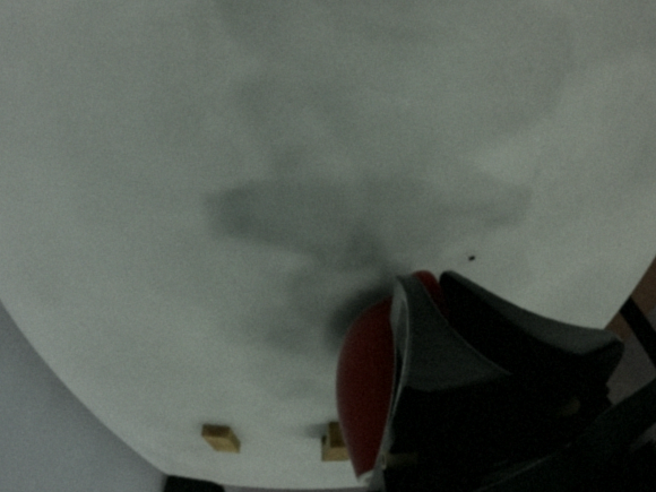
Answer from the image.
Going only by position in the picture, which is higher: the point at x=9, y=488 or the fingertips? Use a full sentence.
In the picture, the fingertips appear higher than the point at x=9, y=488.

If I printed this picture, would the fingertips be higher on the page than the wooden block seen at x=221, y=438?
Yes.

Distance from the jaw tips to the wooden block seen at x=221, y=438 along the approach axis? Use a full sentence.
Along where the gripper points, the separation between its tips and the wooden block seen at x=221, y=438 is 7.1 centimetres.

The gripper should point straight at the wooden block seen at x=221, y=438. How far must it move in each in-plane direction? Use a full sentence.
Relative to where the gripper currently aims, the wooden block seen at x=221, y=438 lies 12.2 centimetres to the left and 23.5 centimetres down.

